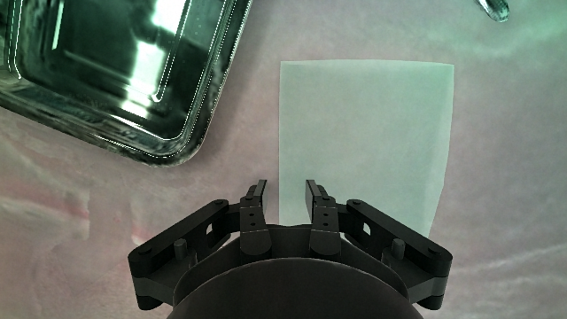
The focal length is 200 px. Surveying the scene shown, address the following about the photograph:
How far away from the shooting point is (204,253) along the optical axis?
11.0 cm

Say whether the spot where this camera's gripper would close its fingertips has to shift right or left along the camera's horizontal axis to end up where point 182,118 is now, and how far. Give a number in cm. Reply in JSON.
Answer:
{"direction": "left", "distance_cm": 9.0}

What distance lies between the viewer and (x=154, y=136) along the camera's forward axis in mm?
177

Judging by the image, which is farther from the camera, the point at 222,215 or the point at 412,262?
the point at 222,215

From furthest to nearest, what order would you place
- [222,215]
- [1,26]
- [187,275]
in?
[1,26] → [222,215] → [187,275]

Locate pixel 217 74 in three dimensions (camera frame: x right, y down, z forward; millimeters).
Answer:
(-49, -63, 150)

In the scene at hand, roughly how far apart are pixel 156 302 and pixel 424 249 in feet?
0.38

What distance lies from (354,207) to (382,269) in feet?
0.16

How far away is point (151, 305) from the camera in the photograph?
84 mm

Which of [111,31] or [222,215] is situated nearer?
[222,215]

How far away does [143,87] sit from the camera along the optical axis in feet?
0.56

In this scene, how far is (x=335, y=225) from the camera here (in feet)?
0.31

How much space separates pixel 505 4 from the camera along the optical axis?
0.508ft

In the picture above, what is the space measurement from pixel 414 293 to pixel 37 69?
29.5 cm

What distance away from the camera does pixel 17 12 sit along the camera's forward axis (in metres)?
0.16

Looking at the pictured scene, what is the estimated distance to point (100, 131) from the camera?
162 millimetres

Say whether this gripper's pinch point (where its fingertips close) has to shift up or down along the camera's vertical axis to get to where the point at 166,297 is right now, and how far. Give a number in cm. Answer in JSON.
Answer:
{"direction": "down", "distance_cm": 2.5}

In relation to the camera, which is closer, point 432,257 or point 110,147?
point 432,257

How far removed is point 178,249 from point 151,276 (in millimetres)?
13

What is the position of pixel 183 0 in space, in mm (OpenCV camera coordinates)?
(-76, -122, 155)

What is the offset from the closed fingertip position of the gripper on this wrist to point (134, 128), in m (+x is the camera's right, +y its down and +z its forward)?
(-0.133, -0.056, 0.002)

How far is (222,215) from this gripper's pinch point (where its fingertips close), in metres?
0.06

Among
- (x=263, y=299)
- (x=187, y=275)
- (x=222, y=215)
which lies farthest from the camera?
(x=222, y=215)

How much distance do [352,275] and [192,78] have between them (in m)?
0.18

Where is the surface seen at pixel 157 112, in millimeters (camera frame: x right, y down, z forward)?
(-108, -40, 174)

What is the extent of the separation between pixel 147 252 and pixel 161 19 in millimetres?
170

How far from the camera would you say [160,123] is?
0.577 feet
